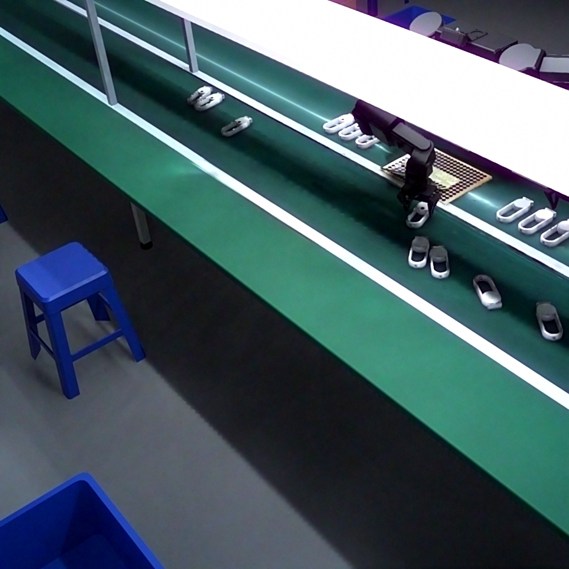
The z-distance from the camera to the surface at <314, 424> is 3.23m.
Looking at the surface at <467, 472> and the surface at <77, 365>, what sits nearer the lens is the surface at <467, 472>.
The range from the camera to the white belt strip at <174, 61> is 4.03m.
